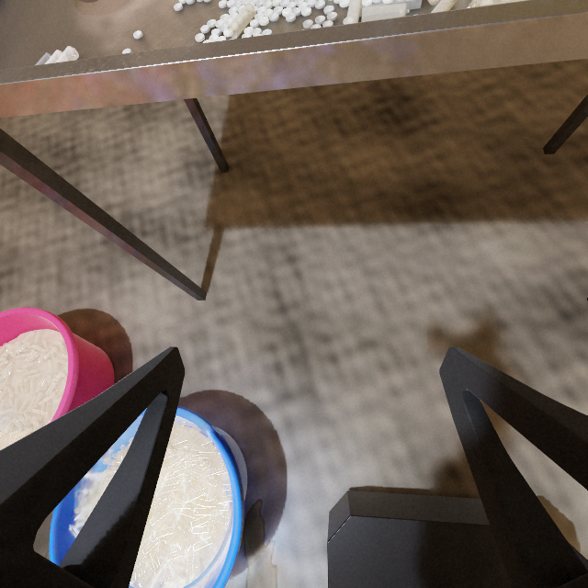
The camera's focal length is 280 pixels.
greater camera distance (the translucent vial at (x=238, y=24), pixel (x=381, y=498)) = Pixel (x=381, y=498)
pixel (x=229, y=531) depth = 92 cm
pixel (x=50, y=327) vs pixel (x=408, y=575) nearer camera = Pixel (x=408, y=575)
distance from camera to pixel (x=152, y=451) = 9 cm
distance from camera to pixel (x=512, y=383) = 8 cm
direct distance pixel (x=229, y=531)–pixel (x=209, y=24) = 126 cm
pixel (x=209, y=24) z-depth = 39 cm
